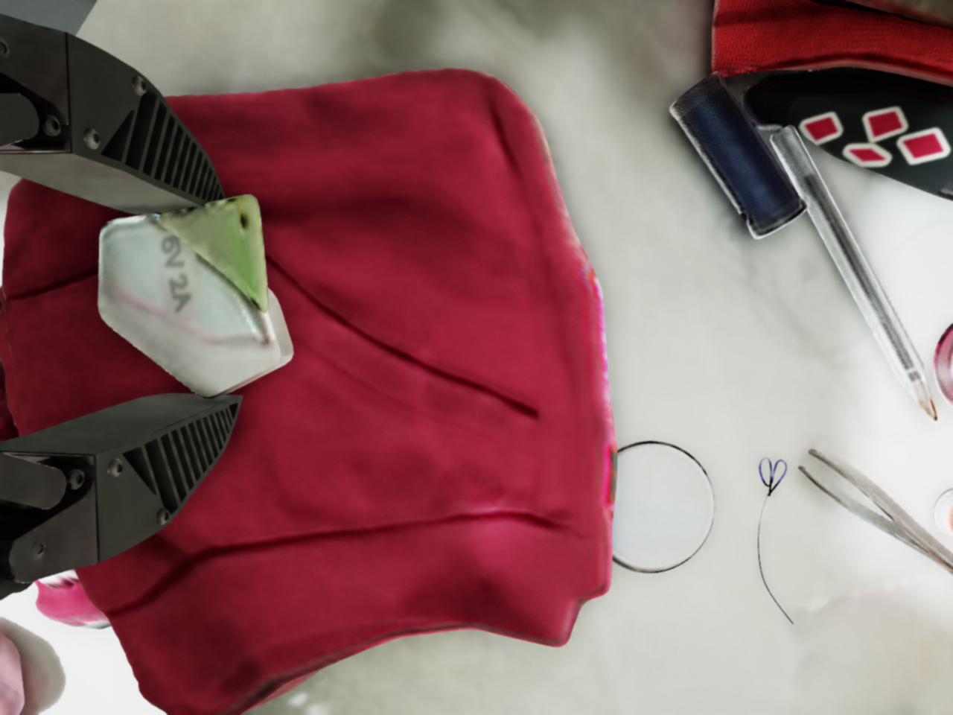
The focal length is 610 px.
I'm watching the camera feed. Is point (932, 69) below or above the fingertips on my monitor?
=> above
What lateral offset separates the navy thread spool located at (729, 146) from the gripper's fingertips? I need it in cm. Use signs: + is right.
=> 17.0
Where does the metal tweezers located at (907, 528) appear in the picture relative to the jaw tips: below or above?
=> below
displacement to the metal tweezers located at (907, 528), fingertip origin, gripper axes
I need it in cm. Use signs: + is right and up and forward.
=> 24.8, -8.7, 7.4
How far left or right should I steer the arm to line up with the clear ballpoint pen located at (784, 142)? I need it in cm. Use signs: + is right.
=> 19.5
